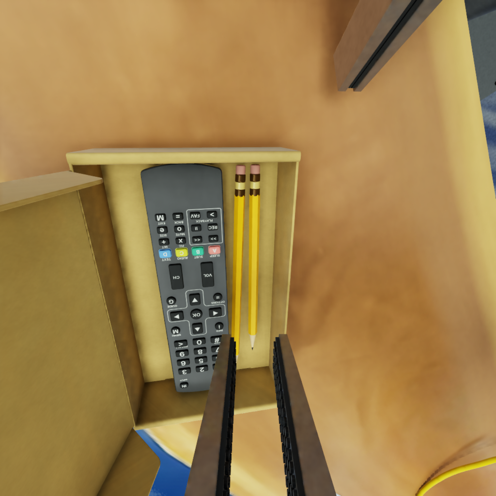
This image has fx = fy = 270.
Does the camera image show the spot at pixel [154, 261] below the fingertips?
No.
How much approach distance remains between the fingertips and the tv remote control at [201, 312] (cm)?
5.7 cm.
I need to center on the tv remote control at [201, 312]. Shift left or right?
Left.
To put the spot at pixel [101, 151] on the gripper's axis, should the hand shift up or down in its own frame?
Up.
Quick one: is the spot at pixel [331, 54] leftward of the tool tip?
No.
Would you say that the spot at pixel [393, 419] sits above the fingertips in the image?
No.
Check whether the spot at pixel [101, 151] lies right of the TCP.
No.
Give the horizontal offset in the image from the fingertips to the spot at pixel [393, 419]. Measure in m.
0.179 m right.
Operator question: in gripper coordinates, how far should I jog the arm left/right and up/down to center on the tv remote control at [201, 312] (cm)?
3.9 cm left, 1.2 cm down.
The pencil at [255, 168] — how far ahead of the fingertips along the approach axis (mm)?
72 mm.
